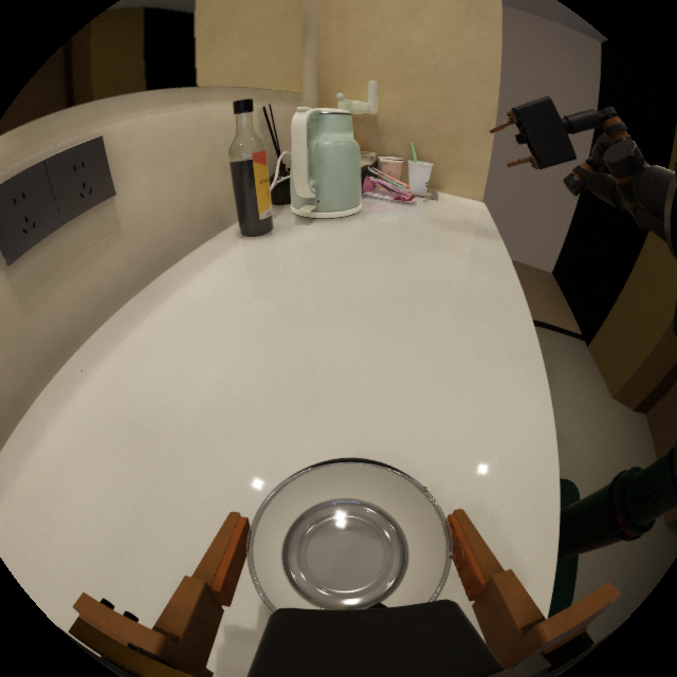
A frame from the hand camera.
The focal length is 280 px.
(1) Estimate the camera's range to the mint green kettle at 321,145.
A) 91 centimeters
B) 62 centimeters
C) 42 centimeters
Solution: C) 42 centimeters
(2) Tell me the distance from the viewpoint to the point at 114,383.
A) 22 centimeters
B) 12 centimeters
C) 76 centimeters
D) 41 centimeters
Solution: A) 22 centimeters
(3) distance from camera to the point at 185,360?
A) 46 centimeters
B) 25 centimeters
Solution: B) 25 centimeters
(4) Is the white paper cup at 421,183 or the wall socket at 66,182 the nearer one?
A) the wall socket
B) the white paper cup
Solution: A) the wall socket
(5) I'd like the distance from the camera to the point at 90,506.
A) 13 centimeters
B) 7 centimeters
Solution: A) 13 centimeters
